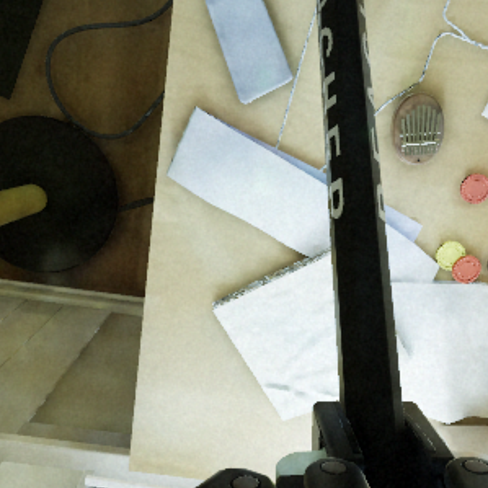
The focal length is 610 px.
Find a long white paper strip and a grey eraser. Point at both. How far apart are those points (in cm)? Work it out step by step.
Long white paper strip: pixel (232, 164), depth ≈ 62.6 cm
Grey eraser: pixel (240, 36), depth ≈ 59.8 cm
Gap across the image ≈ 12.0 cm
Depth gap = 62.6 - 59.8 = 2.8 cm
Total distance = sqrt(gap across the image^2 + depth gap^2) = sqrt(12.0^2 + 2.8^2) = 12.3 cm
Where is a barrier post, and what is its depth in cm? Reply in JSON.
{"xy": [28, 178], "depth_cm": 133.5}
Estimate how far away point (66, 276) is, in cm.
145.2
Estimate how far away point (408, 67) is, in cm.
62.1
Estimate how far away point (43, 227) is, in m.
1.371
